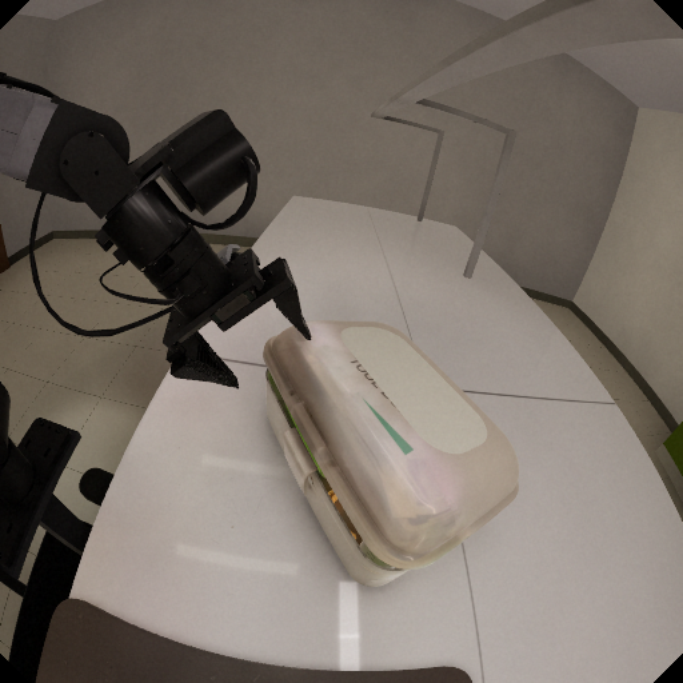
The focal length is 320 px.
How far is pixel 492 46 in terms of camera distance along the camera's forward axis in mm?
200

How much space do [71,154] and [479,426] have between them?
0.371 metres

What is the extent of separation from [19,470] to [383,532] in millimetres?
364

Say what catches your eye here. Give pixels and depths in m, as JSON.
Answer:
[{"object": "beige storage box", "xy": [451, 455], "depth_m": 0.221}]

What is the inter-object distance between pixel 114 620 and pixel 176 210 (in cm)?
37.0

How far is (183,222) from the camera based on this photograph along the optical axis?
212mm

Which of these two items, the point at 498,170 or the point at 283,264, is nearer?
the point at 283,264

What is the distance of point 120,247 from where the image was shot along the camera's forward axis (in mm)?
191

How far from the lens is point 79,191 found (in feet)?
0.432

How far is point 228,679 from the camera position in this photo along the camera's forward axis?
0.146m

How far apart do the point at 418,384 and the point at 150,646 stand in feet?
1.181

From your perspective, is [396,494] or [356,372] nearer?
[396,494]

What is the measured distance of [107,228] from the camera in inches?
6.98

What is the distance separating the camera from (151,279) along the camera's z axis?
0.214 metres

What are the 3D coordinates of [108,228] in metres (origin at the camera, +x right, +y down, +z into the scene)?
(-0.168, -0.081, 0.177)

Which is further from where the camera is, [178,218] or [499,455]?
[499,455]

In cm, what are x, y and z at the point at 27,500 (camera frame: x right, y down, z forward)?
(-33.9, 17.2, 19.1)

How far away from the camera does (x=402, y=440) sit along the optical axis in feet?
0.735
